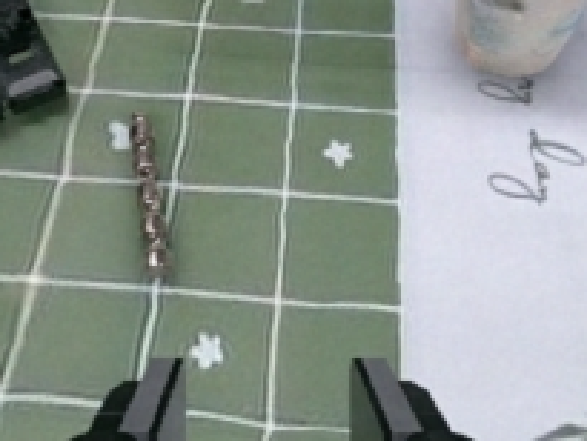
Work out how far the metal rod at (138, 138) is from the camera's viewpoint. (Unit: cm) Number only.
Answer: 33.8
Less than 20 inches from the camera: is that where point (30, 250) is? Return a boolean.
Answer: True
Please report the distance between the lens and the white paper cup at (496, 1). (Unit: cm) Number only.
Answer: 32.7
